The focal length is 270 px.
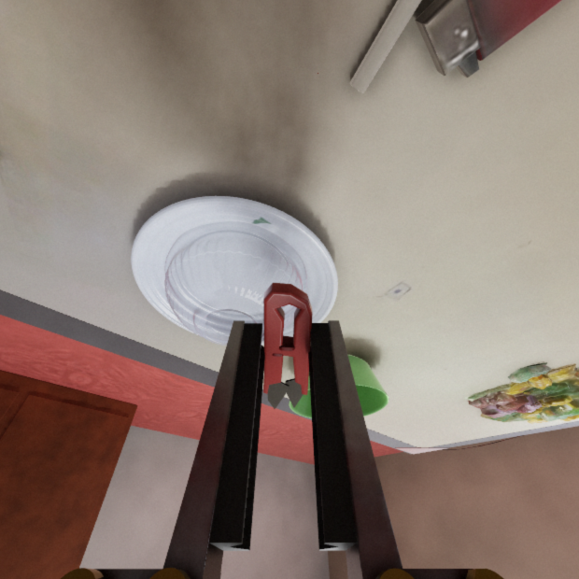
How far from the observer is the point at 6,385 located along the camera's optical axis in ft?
4.36

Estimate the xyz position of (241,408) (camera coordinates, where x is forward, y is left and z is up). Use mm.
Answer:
(88, 15, -38)

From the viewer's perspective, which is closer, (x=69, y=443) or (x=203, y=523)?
(x=203, y=523)

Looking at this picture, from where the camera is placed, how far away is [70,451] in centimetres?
136.7

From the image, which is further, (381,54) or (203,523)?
(381,54)

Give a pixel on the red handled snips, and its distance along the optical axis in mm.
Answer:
[278,299], 98 mm

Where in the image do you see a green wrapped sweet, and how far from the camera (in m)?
(536, 391), 0.319 m

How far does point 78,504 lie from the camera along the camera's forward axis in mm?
1301

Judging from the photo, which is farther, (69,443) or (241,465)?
(69,443)

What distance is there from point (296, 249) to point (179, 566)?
0.14 metres

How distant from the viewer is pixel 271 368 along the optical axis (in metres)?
0.13

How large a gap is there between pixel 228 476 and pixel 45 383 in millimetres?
1896

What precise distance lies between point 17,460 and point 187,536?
1.81m

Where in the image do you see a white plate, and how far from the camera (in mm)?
[315, 252], 157 mm

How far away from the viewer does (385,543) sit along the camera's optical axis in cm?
6.4

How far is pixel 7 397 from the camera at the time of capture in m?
1.30

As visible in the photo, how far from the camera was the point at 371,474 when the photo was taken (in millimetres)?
74

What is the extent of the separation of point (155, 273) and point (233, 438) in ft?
0.43

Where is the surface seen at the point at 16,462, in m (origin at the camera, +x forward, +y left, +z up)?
(1.225, 1.210, -0.767)

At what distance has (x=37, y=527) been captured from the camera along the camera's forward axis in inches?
46.57

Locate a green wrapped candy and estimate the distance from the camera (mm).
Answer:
(518,375), 295 mm
